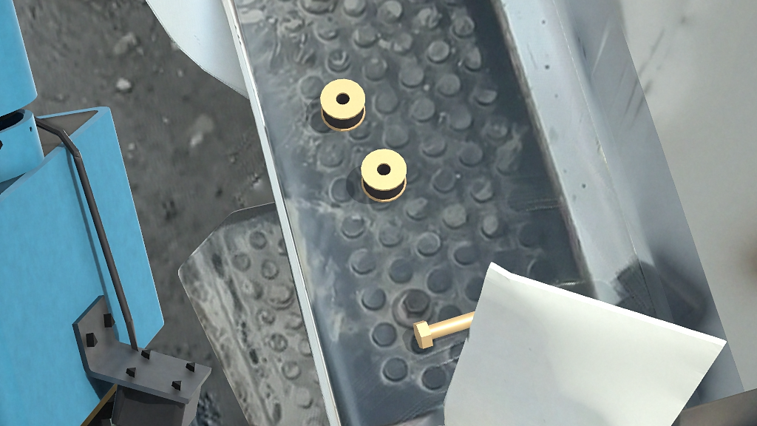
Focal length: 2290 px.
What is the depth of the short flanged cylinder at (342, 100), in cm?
132.1
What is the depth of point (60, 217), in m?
0.754
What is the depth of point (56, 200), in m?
0.753
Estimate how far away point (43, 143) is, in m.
0.780
